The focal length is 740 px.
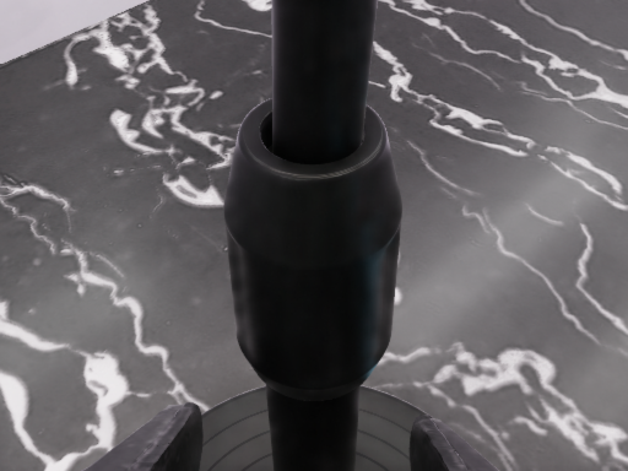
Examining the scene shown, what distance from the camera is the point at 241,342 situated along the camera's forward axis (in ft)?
0.376

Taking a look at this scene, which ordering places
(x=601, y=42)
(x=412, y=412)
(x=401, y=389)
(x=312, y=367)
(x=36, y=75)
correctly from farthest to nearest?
1. (x=601, y=42)
2. (x=36, y=75)
3. (x=401, y=389)
4. (x=412, y=412)
5. (x=312, y=367)

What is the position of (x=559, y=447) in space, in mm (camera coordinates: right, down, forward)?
(75, 65, 226)

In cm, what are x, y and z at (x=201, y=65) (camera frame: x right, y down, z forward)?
(-5.5, -8.3, 36.0)

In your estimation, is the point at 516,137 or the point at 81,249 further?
the point at 516,137

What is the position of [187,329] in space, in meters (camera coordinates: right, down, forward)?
(-0.044, 0.032, 0.254)

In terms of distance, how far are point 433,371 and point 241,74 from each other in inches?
7.13

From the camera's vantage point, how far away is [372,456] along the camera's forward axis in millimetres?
204

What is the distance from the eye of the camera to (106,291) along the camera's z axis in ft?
0.870

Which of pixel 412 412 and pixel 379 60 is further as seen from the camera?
pixel 379 60

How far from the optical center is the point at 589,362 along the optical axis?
0.809 ft

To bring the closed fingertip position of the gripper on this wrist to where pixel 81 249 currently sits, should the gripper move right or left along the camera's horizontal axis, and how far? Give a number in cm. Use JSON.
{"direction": "left", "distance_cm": 8.6}

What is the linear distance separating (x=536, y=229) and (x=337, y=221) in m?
0.215

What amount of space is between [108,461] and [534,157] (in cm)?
25.1

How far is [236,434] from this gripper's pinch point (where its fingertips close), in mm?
76

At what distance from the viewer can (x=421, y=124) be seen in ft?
1.084

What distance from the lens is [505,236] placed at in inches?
11.22

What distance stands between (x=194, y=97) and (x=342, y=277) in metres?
0.264

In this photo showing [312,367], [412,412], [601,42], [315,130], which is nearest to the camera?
[315,130]

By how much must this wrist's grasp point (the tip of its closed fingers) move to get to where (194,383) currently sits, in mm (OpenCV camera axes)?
(-37, 16, 100)

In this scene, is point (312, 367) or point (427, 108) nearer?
point (312, 367)

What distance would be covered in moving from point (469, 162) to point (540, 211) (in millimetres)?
38

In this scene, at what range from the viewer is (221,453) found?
20.5 cm

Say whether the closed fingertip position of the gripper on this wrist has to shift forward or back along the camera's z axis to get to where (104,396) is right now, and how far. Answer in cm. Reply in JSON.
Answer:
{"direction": "forward", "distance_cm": 9.7}

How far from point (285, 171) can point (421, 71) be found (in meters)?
0.286

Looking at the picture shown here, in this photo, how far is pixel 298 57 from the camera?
77mm

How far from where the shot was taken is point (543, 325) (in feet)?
0.842
